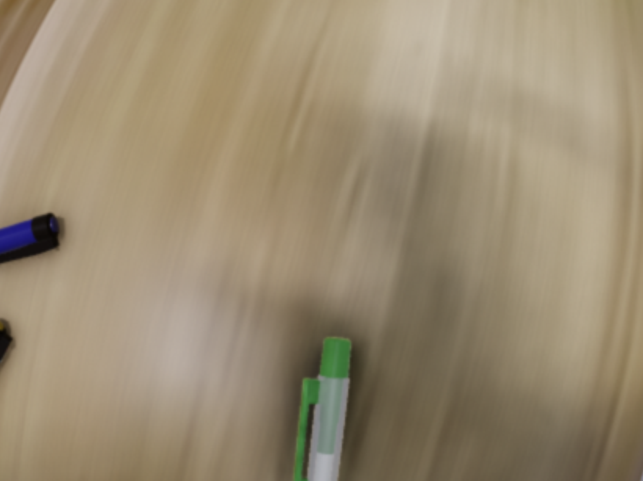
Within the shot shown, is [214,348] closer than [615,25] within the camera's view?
Yes

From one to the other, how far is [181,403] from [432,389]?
0.286 ft

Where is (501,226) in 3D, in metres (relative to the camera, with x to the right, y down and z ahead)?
(0.067, -0.006, 0.158)

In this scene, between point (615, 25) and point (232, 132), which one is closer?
point (232, 132)

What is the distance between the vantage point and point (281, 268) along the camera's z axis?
0.150 metres

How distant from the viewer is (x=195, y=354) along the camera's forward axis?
143 mm

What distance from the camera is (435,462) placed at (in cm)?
14.2

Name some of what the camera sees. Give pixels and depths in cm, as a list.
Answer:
- blue pen [19,245]: 13.9 cm

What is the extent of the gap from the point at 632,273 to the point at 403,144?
0.113 meters

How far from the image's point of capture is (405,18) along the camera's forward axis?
0.561 feet

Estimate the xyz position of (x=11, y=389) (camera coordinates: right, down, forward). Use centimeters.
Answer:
(-12.0, 5.4, 13.6)

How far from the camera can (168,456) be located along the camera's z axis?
136 mm

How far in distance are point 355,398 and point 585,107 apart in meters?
0.158

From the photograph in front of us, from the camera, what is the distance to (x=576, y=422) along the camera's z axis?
14.7 cm

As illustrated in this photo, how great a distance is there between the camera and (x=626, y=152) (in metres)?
0.168

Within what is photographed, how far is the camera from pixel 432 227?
156 millimetres

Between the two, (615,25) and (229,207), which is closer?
(229,207)

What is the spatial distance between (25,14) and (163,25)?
0.256 ft
